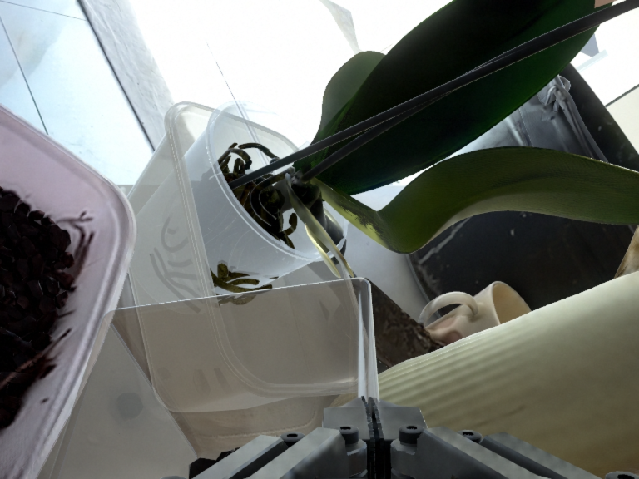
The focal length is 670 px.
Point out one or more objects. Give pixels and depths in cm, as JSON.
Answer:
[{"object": "potted orchid", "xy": [418, 108], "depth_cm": 34.6}]

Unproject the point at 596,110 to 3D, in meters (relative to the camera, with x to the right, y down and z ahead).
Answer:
(0.342, -0.160, 0.822)

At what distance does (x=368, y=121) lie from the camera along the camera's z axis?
35.7cm

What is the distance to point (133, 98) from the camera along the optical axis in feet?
6.00

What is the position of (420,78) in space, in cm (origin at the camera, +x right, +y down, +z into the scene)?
(6.5, -10.4, 43.0)

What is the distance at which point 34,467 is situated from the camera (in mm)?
260

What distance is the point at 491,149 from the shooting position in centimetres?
29.6

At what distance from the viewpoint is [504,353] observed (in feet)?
1.35

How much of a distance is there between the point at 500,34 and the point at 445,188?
0.526 feet

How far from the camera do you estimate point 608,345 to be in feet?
1.21

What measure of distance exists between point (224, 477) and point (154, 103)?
6.126 ft

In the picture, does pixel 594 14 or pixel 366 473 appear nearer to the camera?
pixel 366 473

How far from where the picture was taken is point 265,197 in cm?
41.8

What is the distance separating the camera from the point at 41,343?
1.067 feet

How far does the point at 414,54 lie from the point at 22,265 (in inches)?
10.35

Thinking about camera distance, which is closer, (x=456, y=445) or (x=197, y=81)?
(x=456, y=445)

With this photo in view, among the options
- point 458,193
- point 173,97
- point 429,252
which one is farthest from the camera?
point 173,97

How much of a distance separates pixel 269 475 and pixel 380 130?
260mm
